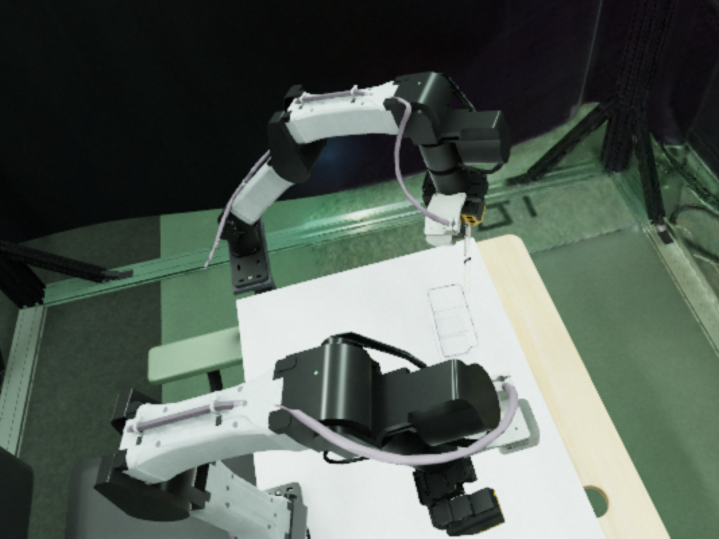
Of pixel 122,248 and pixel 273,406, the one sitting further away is pixel 122,248.
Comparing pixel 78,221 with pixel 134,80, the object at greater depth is pixel 78,221.
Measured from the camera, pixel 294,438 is 0.51 meters away.
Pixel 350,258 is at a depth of 2.14 meters.
